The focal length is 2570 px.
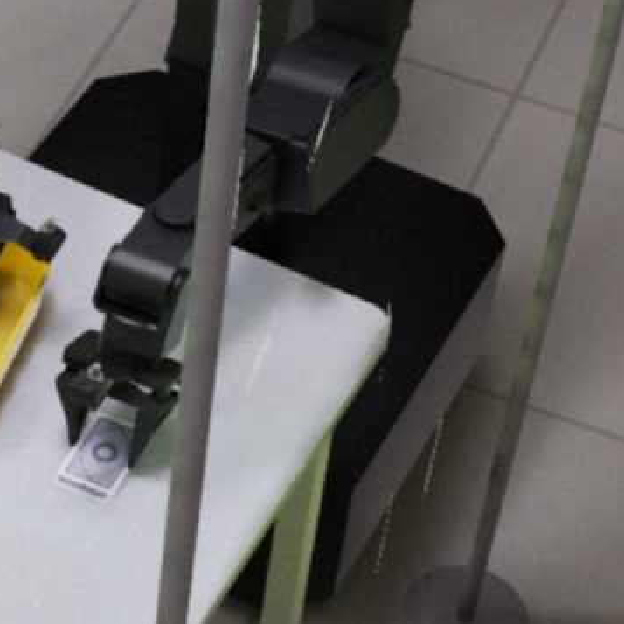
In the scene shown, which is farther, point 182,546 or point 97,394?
point 97,394

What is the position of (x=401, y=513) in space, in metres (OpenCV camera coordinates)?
(0.115, 0.260, 3.325)

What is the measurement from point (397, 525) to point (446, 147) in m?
0.732

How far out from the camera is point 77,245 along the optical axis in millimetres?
2556

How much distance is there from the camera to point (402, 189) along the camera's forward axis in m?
3.391

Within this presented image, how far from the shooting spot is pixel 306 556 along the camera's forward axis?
2755mm

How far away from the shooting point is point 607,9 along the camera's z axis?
249.7 cm

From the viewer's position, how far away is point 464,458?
340.1cm

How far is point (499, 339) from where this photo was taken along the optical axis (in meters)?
3.558

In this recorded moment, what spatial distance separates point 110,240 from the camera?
2.566m

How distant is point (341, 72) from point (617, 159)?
1450 mm

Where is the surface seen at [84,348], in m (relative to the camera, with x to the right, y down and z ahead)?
(-0.205, 0.033, 2.321)

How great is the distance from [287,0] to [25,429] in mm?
700

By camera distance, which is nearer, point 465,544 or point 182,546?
point 182,546

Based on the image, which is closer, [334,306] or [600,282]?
[334,306]

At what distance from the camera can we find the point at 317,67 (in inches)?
97.11

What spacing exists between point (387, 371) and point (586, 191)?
0.741 metres

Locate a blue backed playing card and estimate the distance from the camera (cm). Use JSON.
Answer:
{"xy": [100, 469], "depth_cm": 235.4}
